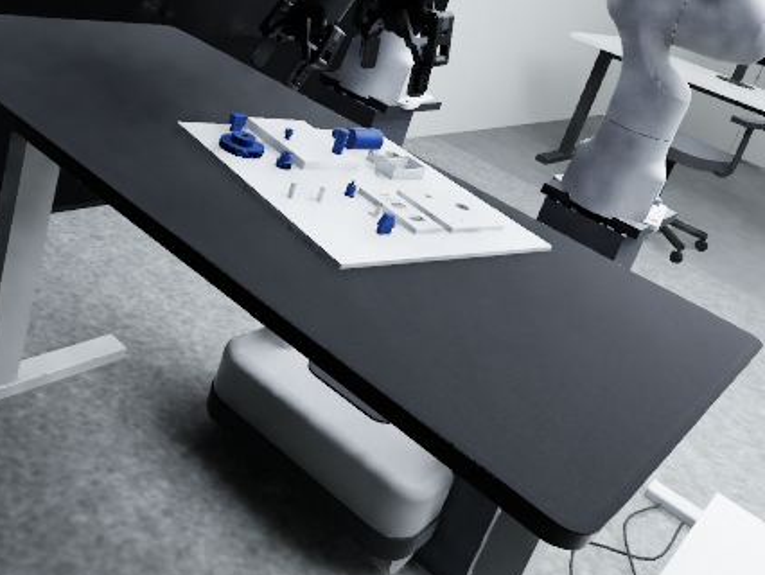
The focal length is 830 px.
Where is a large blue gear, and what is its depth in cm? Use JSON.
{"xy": [227, 141], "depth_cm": 111.7}
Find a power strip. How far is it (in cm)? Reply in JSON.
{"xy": [670, 496], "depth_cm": 198.9}
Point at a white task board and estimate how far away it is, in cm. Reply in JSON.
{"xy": [343, 232], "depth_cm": 97.3}
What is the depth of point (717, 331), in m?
1.04
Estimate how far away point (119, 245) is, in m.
2.41
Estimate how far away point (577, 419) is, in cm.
75.2
